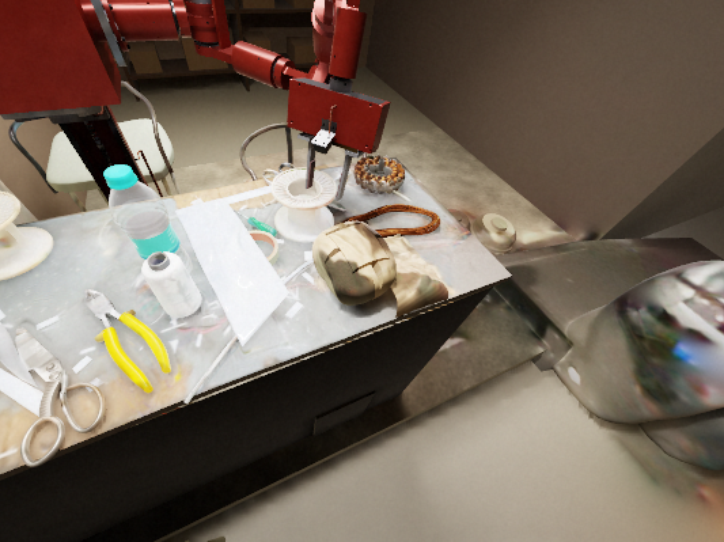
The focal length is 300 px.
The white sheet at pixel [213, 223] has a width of 11.2 centimetres.
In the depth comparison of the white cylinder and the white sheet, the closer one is the white cylinder.
